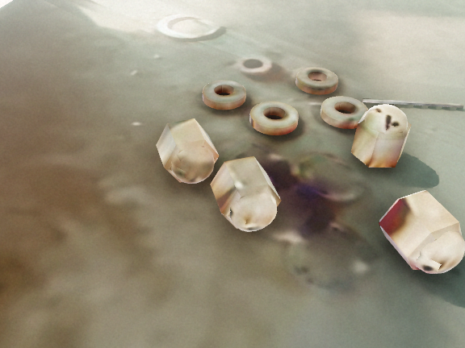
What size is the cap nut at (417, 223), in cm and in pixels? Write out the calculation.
True span ≈ 2.3 cm
Edges: (397, 199), (453, 267)
Apparent span = √((453 - 397)² + (267 - 199)²) = 88 px
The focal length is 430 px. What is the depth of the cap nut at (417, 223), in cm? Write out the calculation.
Depth = focal length · true span / apparent span = 430 · 2.3 / 88 = 11.2 cm
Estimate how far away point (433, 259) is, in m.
0.113
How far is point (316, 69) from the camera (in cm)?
20.5
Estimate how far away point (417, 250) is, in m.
0.115
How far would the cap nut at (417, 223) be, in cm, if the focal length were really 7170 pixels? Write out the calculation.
Depth = focal length · true span / apparent span = 7170 · 2.3 / 88 = 187.4 cm
